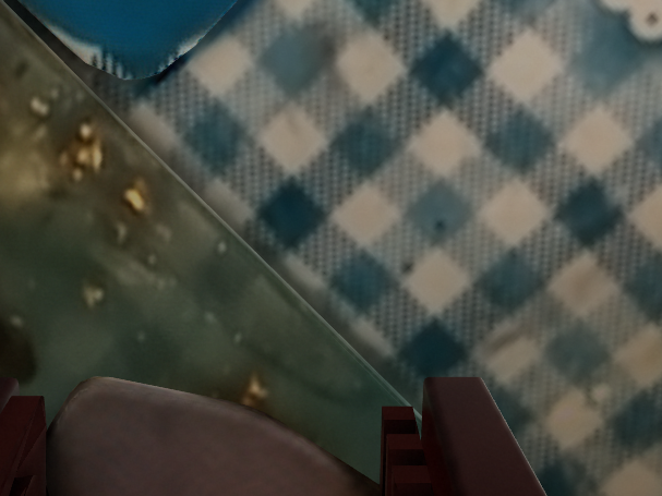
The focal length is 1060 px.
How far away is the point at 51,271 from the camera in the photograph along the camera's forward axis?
6.13 inches

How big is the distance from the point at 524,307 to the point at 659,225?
0.023 meters

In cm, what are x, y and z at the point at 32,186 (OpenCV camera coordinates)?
(-4.3, -0.9, 15.2)

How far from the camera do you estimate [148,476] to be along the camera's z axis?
0.069 metres

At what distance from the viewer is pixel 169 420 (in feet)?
0.223

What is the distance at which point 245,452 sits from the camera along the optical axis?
69 millimetres

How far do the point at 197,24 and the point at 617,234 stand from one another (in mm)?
69

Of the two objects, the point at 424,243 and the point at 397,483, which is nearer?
the point at 397,483

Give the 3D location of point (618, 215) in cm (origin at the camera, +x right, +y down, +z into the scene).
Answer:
(4.3, -0.5, 15.9)

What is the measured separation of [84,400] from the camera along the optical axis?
0.067m

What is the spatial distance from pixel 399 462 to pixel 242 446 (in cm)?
1.1

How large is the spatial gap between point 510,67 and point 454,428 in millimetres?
98

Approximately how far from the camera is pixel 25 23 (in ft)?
0.489

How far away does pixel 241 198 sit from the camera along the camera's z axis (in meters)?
0.158

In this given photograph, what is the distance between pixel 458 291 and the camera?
0.162 m

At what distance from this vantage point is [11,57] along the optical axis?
147 mm

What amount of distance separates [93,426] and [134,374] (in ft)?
0.307

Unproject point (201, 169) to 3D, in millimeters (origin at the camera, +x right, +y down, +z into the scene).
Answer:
(-19, -12, 157)

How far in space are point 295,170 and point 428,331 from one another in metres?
0.032

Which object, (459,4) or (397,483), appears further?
(459,4)

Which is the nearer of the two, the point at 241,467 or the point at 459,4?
the point at 241,467
